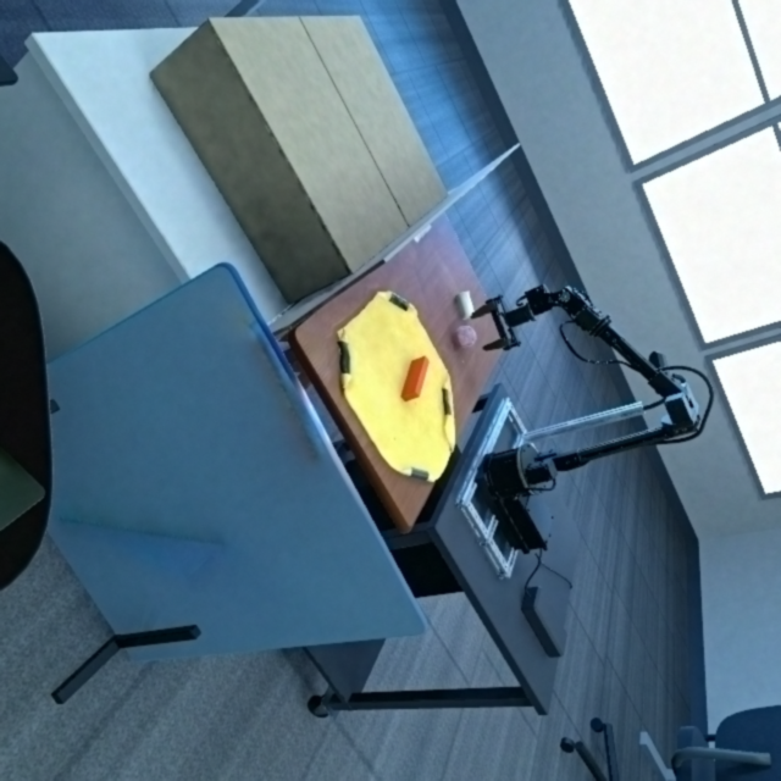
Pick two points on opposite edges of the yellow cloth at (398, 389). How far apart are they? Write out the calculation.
True size ≈ 29.0 cm
Endpoints: (359, 312), (441, 473)
Size in pixels = √((441 − 359)² + (473 − 312)²) = 181 px
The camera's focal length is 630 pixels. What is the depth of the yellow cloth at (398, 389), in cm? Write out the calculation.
Distance from the camera = focal length × true size / size in pixels = 630 × 29.0 / 181 = 100.9 cm
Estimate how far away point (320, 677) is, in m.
1.62
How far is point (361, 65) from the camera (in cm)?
116.8
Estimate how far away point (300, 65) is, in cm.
98.6
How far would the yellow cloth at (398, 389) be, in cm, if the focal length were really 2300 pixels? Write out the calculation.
Distance from the camera = focal length × true size / size in pixels = 2300 × 29.0 / 181 = 368.5 cm
